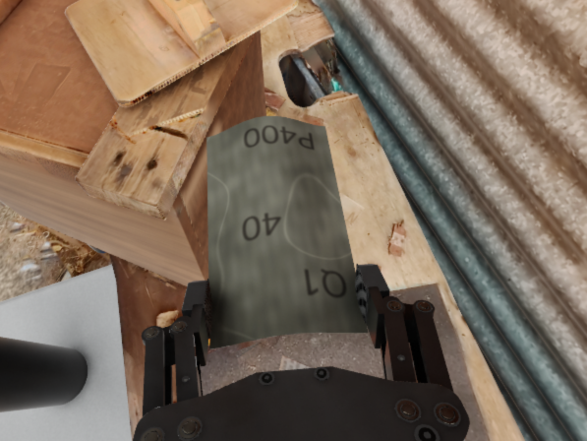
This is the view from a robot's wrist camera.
- distance camera to the spot at column 33, row 45: 31.6 cm
- distance from camera to the light wooden board at column 196, row 22: 25.2 cm
- the small veneer scrap at column 397, row 240 range from camera: 49.1 cm
- farther one between the spot at column 283, row 259 and the spot at column 144, row 48: The spot at column 144, row 48
- farther from camera (the spot at column 216, row 219 vs the spot at column 65, row 391): The spot at column 65, row 391
- camera depth of the spot at column 215, row 58: 28.5 cm
